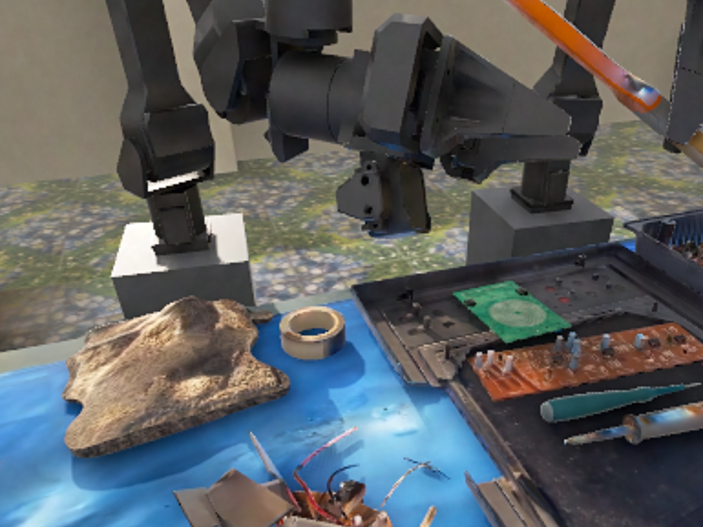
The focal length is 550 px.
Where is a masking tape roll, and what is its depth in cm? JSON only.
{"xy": [320, 345], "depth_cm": 45.1}
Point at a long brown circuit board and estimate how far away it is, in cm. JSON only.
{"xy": [614, 354], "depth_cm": 45.1}
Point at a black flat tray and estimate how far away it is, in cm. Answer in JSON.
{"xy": [694, 500], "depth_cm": 33.4}
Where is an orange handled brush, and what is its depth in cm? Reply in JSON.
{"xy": [535, 10], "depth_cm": 32.8}
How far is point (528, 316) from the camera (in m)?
0.489
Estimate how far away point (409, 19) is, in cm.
27.2
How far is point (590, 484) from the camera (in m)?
0.344
